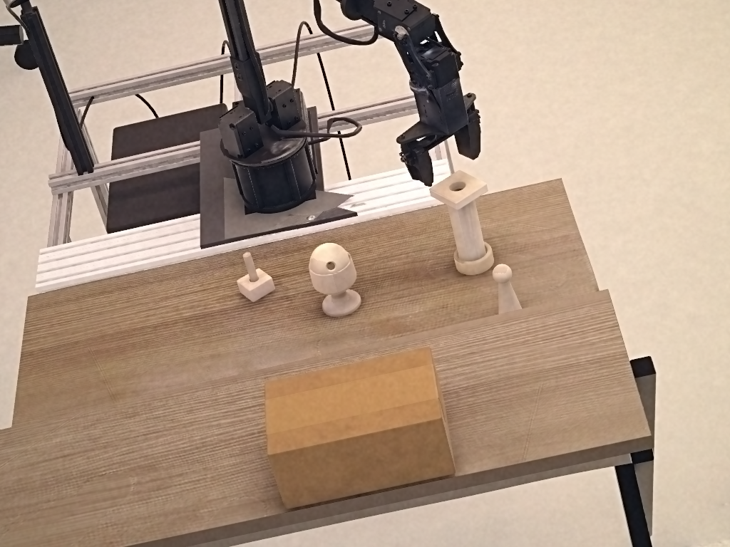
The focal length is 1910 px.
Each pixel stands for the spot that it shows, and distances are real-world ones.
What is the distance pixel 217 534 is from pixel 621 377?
37.3cm

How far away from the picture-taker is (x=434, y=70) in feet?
6.166

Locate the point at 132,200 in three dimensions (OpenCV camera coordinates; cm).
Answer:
(-29.7, -9.3, 244.0)

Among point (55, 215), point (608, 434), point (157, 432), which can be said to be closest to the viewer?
point (608, 434)

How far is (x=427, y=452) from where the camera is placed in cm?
158.8

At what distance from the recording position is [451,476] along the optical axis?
1.605m

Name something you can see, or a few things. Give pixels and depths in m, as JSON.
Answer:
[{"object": "wooden egg cup", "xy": [341, 305], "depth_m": 2.036}, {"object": "tall thick wooden cylinder", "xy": [469, 231], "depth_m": 2.018}, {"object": "small flared wooden post", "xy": [505, 292], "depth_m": 1.952}, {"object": "wooden square plate", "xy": [458, 197], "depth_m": 1.983}, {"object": "light wooden ring", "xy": [483, 264], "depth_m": 2.038}, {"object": "wooden ball", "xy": [335, 253], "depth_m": 2.001}]

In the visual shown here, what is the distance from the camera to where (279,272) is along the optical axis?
83.70 inches

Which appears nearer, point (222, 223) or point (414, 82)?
point (414, 82)

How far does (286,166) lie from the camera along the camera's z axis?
2200 millimetres

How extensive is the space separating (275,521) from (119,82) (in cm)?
110.2

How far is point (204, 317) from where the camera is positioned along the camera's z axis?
6.852 feet

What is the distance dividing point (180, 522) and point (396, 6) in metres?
0.571

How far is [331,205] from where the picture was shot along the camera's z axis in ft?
7.283

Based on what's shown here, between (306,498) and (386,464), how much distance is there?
7.5 cm

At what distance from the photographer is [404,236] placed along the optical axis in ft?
6.986

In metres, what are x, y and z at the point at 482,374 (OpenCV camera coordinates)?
(0.105, 0.090, 1.702)

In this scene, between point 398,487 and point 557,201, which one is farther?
point 557,201
